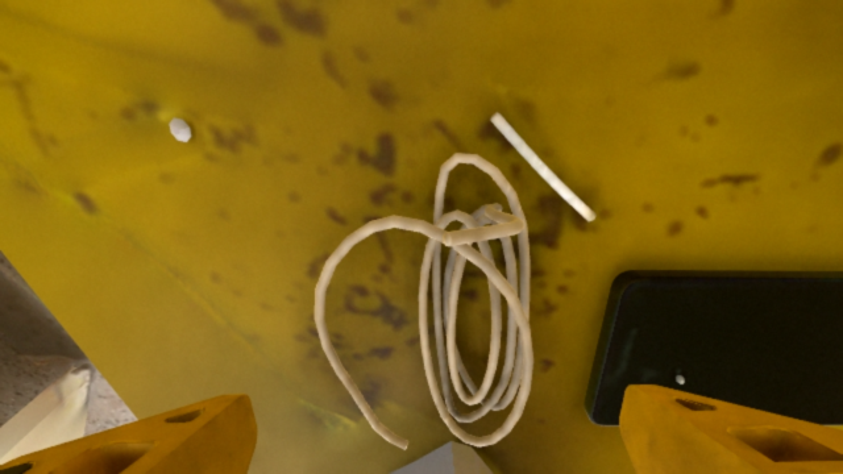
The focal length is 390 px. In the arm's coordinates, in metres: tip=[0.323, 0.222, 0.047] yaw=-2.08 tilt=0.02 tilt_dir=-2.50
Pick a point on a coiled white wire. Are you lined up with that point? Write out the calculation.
Coiled white wire: pixel (515, 220)
Spot straight below the gripper: (428, 286)
Error right in the picture ≈ 0.019 m
Error up in the picture ≈ 0.039 m
Picture right, in the arm's axes = (cos(yaw), sin(yaw)) = (cos(-2.08), sin(-2.08)) = (-0.487, -0.873)
Picture up, in the arm's axes = (-sin(yaw), cos(yaw)) = (0.873, -0.487)
Move = error right × picture right + error up × picture up = 0.019 × (-0.487, -0.873) + 0.039 × (0.873, -0.487) = (0.025, -0.036) m
Goal = tip + move = (0.323, 0.222) + (0.025, -0.036) = (0.348, 0.186) m
Distance to move = √(0.025² + (-0.036)²) = 0.044 m
Lined up (within 0.02 m)? 0.044 ≥ 0.02, so no
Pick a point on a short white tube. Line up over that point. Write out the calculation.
Short white tube: pixel (526, 153)
Spot straight below the gripper: (428, 286)
Error right in the picture ≈ 0.031 m
Error up in the picture ≈ 0.048 m
Picture right, in the arm's axes = (cos(yaw), sin(yaw)) = (cos(-2.08), sin(-2.08)) = (-0.487, -0.873)
Picture up, in the arm's axes = (-sin(yaw), cos(yaw)) = (0.873, -0.487)
Move = error right × picture right + error up × picture up = 0.031 × (-0.487, -0.873) + 0.048 × (0.873, -0.487) = (0.027, -0.050) m
Goal = tip + move = (0.323, 0.222) + (0.027, -0.050) = (0.350, 0.172) m
Distance to move = √(0.027² + (-0.050)²) = 0.057 m
Already lined up (within 0.02 m)? 0.057 ≥ 0.02, so no
